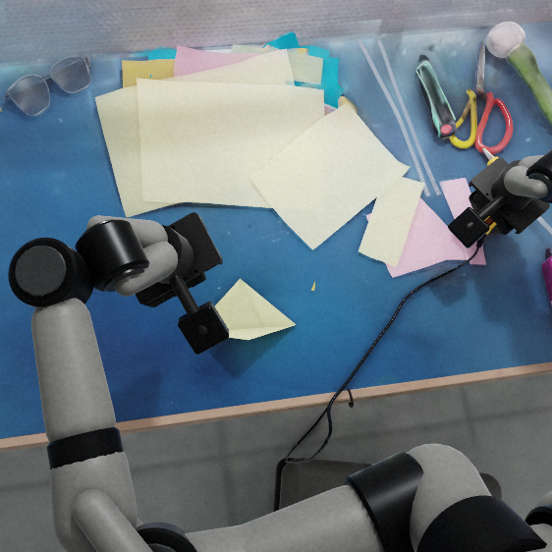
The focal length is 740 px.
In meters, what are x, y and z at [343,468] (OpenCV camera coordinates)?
(0.141, 0.404, 1.557)

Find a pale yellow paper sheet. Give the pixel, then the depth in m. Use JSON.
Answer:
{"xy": [385, 230], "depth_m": 1.121}

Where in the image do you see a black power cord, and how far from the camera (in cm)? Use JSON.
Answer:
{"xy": [332, 400], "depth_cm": 102.2}

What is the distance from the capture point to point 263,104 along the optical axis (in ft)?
3.842

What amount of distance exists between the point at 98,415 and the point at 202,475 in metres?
1.113

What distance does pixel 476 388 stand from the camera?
1831mm

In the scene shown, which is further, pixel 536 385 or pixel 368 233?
pixel 536 385

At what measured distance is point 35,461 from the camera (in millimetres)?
1683

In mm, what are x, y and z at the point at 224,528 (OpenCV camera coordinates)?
(-45, 222, 649)

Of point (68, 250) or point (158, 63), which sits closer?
point (68, 250)

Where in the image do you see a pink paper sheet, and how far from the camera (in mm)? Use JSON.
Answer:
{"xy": [432, 237], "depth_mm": 1126}

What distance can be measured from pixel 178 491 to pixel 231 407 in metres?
0.757

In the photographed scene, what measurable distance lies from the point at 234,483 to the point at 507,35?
1109mm

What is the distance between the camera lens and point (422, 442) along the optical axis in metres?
1.773

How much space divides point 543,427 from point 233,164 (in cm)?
112.7

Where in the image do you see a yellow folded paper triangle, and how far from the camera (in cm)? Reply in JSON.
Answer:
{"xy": [257, 320], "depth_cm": 105.8}

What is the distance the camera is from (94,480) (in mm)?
620

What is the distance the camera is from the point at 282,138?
1.156 meters

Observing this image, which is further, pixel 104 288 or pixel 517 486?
pixel 517 486

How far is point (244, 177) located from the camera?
113.1 centimetres

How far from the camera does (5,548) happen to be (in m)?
1.614
